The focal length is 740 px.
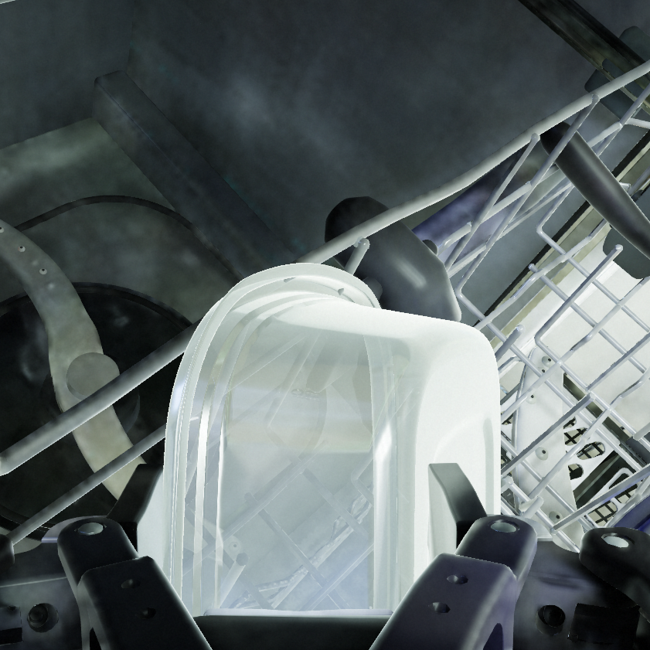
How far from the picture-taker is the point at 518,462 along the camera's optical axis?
391 millimetres

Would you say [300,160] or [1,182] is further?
[1,182]

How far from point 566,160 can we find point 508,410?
0.467 feet

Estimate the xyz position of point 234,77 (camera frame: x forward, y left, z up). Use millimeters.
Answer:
(807, 99, 269)

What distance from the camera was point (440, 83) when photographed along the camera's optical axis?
24.56 inches

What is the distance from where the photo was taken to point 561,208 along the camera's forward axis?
59.9 centimetres

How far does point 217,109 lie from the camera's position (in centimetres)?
85.4

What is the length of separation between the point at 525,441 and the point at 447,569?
36.2 cm

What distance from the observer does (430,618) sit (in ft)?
0.325

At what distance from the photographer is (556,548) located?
142 mm

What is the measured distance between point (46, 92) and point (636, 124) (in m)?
0.685

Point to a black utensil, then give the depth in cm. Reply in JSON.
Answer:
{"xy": [606, 198], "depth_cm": 40.1}

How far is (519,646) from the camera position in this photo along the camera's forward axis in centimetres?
13.5

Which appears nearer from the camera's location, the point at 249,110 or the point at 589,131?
the point at 589,131

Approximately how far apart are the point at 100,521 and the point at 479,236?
0.356m

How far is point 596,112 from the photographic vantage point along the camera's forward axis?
542 mm

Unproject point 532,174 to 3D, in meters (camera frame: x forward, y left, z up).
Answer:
(0.500, -0.138, 0.101)
